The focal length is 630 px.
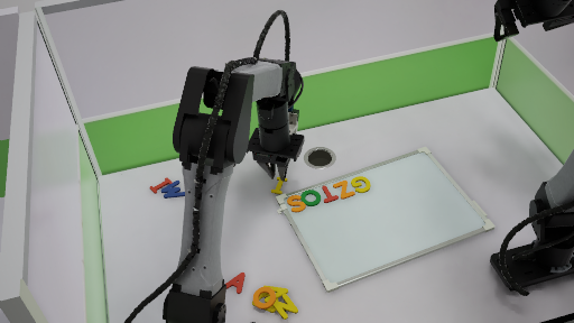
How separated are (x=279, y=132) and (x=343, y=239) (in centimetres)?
23.3

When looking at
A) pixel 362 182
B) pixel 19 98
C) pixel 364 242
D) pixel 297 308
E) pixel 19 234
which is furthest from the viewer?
pixel 362 182

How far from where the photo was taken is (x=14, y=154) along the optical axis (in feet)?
2.614

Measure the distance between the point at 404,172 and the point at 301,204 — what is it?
9.06 inches

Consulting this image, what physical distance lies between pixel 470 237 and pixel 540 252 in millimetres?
136

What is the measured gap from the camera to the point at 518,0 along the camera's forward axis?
101.6 cm

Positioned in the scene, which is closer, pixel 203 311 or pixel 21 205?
pixel 21 205

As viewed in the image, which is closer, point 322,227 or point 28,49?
point 28,49

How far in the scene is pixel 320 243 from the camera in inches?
45.96

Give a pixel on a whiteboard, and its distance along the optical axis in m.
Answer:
(377, 228), 1.187 m

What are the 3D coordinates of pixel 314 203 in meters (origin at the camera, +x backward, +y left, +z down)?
(-1.235, -0.054, 0.083)

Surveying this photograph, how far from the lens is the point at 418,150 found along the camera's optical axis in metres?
1.331

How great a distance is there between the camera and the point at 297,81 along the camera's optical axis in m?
1.181

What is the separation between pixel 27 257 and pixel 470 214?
81.7 cm

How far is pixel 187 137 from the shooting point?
857 millimetres

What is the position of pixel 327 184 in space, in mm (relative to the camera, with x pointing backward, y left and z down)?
(-1277, -83, 47)

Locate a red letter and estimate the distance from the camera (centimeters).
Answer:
[237, 279], 111.9 centimeters

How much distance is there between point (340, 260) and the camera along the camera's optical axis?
1.137 meters

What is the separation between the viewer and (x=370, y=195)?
1.249 m
